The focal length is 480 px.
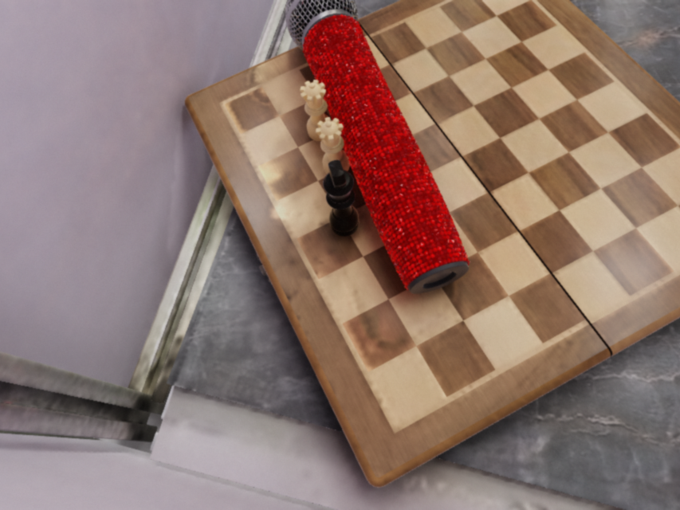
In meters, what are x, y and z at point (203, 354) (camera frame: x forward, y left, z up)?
(0.297, 0.085, -0.062)

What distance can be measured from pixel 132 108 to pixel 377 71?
0.507ft

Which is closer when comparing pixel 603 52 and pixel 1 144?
pixel 1 144

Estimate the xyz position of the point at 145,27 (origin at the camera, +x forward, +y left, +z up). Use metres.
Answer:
(0.296, 0.121, 0.142)

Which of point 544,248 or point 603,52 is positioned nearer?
point 544,248

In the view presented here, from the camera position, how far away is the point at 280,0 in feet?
1.49

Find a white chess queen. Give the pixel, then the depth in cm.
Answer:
[318,103], 29.3 cm

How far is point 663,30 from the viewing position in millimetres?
369

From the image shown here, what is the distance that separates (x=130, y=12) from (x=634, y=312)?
1.095ft

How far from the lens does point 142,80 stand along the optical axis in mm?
302

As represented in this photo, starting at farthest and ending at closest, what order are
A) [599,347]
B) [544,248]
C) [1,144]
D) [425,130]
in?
[425,130]
[544,248]
[599,347]
[1,144]

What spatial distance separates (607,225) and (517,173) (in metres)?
0.06

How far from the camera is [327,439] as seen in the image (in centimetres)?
27.5

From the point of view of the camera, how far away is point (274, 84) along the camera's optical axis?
13.59 inches

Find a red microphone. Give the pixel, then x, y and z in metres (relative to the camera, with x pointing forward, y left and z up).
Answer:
[372,135], at (0.272, -0.019, 0.068)

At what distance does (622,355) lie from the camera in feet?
0.91

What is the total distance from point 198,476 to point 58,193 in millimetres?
177

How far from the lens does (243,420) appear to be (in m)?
0.28

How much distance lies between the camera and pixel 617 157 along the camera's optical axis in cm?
29.9
